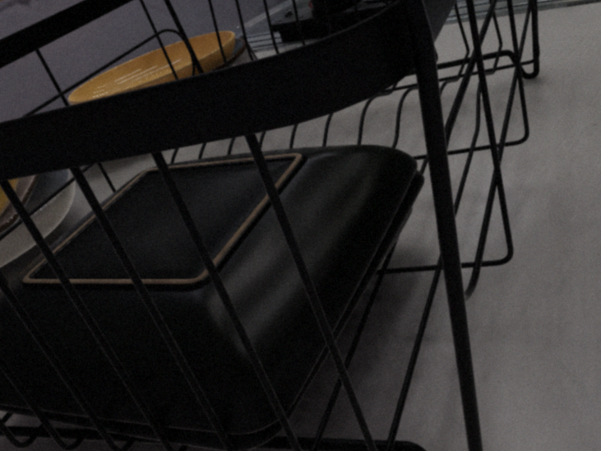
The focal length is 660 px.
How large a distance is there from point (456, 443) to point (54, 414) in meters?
0.156

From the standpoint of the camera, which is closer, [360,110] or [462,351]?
[462,351]

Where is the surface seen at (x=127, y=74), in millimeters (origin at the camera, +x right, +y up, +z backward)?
(-215, 188, -828)

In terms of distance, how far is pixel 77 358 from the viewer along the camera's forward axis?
251 millimetres

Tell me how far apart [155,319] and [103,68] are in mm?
350

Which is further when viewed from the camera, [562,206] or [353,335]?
[562,206]

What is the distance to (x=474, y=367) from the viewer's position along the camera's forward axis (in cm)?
26.5

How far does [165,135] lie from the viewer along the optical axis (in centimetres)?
15.0

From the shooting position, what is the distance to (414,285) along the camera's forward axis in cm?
32.8

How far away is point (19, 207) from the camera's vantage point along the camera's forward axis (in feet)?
0.604

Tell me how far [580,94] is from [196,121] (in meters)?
0.390

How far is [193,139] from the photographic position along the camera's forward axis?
0.486 feet

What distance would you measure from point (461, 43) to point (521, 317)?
1.439 feet

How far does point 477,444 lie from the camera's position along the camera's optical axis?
19.7cm

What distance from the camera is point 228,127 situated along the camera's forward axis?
14.3cm

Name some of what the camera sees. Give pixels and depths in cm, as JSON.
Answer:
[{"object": "black wire dish rack", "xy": [339, 72], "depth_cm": 13.4}]

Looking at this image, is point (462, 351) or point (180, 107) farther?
point (462, 351)

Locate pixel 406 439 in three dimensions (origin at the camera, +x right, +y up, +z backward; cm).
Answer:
(4.0, -8.1, -24.4)
